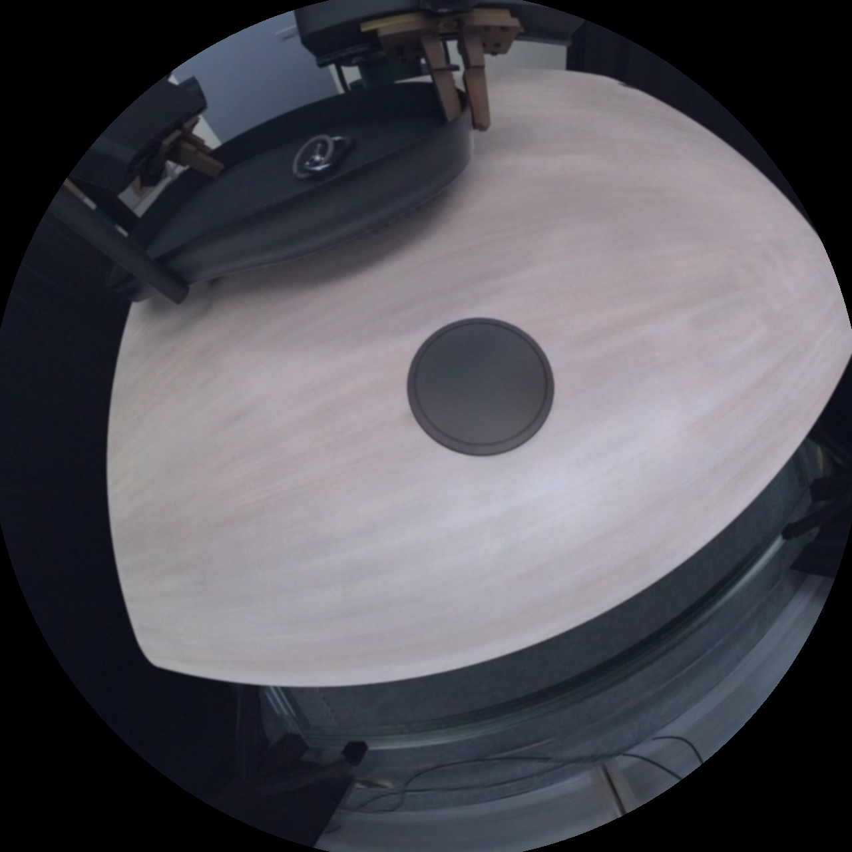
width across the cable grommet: 0.049 metres
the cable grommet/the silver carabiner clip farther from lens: the silver carabiner clip
